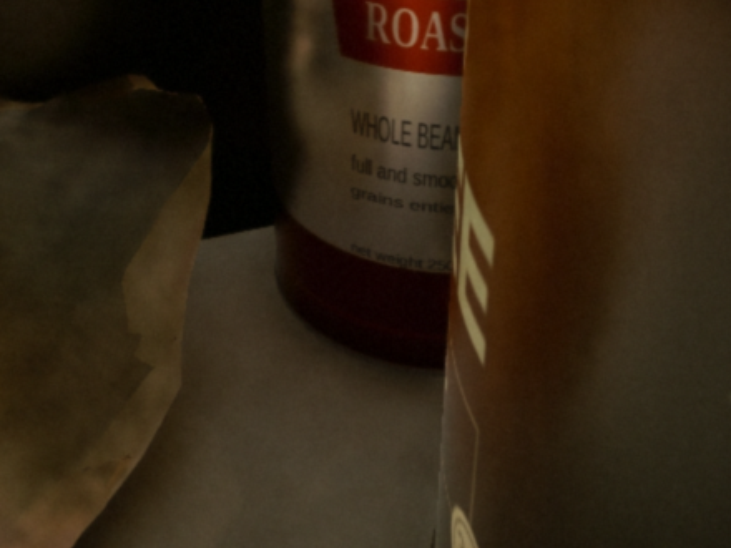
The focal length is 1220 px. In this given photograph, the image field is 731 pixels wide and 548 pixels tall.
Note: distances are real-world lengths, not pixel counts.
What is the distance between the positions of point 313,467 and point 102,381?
2.24 inches

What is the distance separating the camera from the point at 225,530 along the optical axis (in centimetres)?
24.6

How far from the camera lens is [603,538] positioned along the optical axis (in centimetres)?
14.4

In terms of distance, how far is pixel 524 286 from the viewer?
143 mm

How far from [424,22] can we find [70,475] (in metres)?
0.105

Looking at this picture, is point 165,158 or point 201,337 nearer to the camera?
point 165,158

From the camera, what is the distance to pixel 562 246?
13.1cm

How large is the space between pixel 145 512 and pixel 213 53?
12.3cm

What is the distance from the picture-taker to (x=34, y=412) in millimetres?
212

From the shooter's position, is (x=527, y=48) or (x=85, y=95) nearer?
(x=527, y=48)

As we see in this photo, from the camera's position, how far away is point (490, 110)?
0.143 meters

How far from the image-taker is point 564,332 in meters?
0.136

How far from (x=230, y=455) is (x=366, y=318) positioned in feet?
0.143

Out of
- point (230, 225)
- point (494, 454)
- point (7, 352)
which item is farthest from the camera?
point (230, 225)

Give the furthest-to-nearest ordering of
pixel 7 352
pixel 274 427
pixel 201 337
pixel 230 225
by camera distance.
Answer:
1. pixel 230 225
2. pixel 201 337
3. pixel 274 427
4. pixel 7 352

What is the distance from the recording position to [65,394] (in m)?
0.216

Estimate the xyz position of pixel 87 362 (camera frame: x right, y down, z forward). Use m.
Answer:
(-0.050, 0.016, 0.220)

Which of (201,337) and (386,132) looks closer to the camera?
(386,132)

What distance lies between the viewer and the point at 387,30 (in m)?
0.230

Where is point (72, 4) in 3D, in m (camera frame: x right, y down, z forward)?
(-0.070, -0.065, 0.291)

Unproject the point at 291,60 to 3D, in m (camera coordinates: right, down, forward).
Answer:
(-0.015, -0.044, 0.252)
